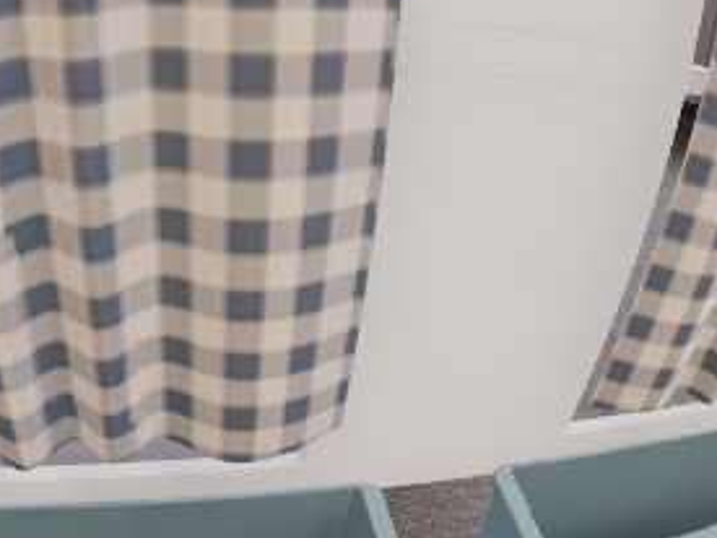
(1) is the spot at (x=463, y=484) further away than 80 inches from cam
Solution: no
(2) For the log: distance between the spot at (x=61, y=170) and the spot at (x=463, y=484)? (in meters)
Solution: Around 1.144 meters.
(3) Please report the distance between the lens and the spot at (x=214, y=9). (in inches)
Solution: It's about 4.7 inches away.
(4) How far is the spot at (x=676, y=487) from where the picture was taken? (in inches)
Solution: Looks like 11.8 inches.
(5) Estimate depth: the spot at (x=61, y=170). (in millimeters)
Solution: It's roughly 127 millimeters from the lens.
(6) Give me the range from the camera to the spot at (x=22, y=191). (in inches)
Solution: Roughly 5.1 inches.
